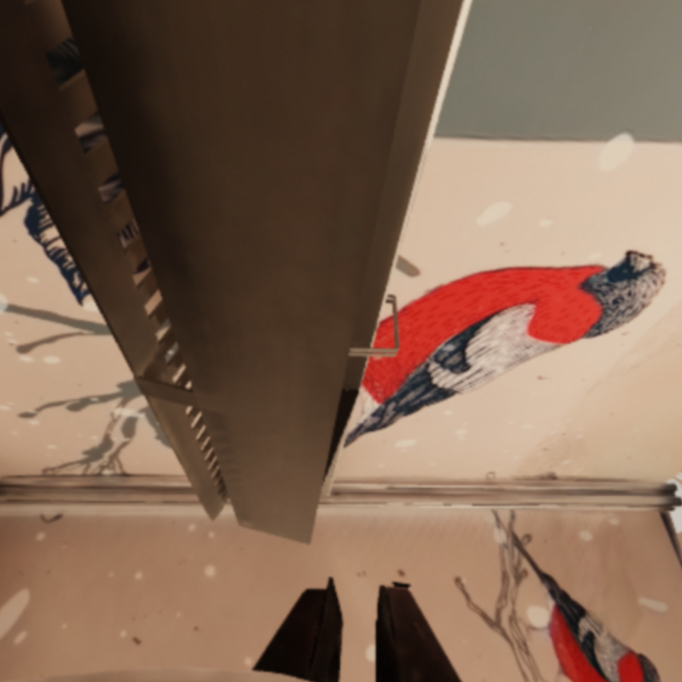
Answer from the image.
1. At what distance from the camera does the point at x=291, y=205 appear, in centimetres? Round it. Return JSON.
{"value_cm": 8}
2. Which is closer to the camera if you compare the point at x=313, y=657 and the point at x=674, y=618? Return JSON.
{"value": "point at x=313, y=657"}
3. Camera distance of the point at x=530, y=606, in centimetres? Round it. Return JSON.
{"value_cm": 70}
